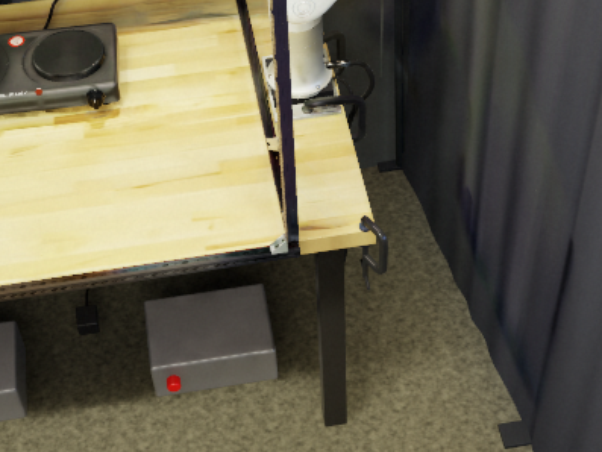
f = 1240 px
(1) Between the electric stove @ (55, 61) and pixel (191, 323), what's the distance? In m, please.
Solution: 0.75
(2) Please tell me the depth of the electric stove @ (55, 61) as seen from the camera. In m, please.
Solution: 2.35
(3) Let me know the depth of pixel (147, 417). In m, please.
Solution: 2.80
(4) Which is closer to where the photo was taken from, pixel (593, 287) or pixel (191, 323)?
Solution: pixel (593, 287)
